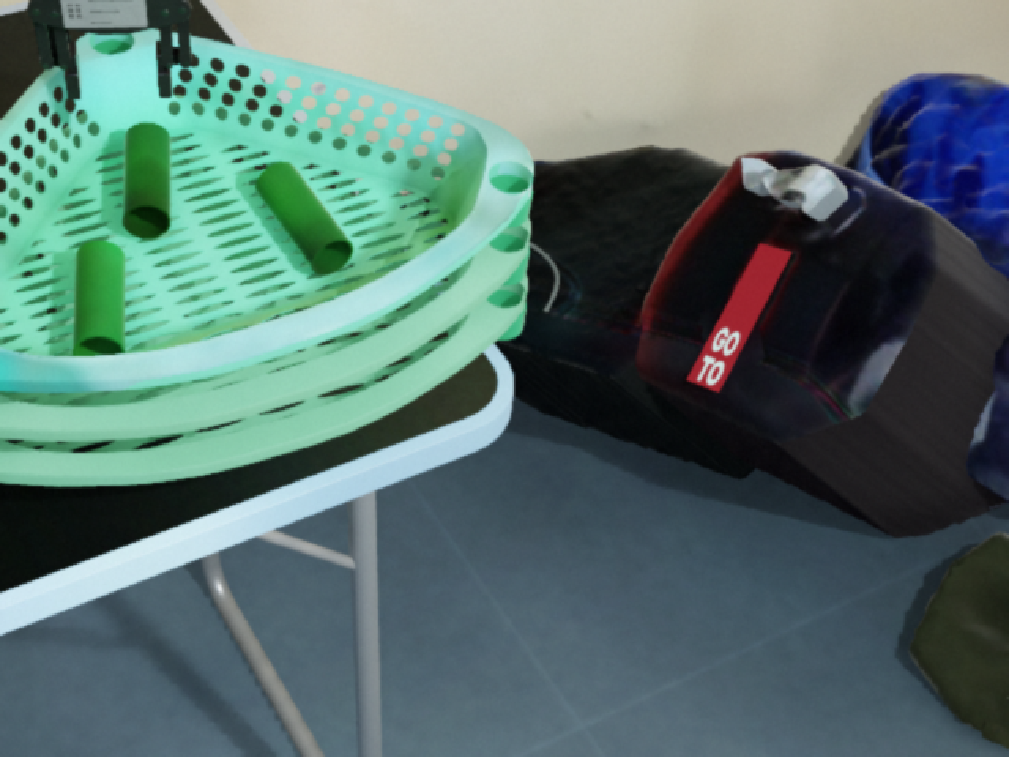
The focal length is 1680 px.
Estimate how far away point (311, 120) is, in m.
1.141
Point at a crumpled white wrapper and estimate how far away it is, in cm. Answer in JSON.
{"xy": [823, 188], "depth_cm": 165.4}
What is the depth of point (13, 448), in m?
1.007
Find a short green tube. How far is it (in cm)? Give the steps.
Pixel: (281, 177)
Edges: (266, 169), (340, 268)
Apparent size = sqrt((340 - 266)**2 + (268 - 169)**2) = 124 px
True size ~ 8.3 cm
Distance from the camera = focal length * true size / apparent size = 1680 * 8.3 / 124 = 112.5 cm
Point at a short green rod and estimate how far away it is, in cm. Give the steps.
Pixel: (145, 196)
Edges: (122, 180), (169, 180)
Apparent size = 169 - 122 = 47 px
True size ~ 3.0 cm
Distance from the camera = focal length * true size / apparent size = 1680 * 3.0 / 47 = 107.2 cm
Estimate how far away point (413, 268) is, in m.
1.038
